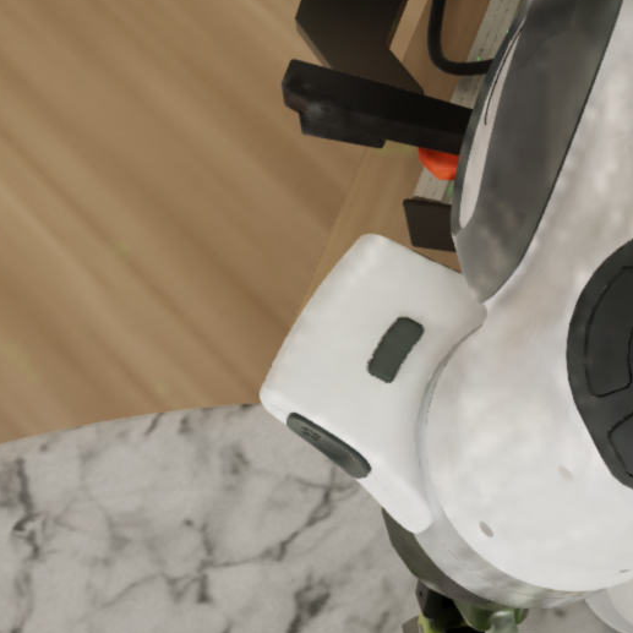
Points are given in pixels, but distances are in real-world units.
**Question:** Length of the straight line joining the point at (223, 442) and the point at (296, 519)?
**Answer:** 0.2ft

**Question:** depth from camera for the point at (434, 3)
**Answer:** 4.6ft

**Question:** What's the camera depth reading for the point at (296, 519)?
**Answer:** 4.1ft

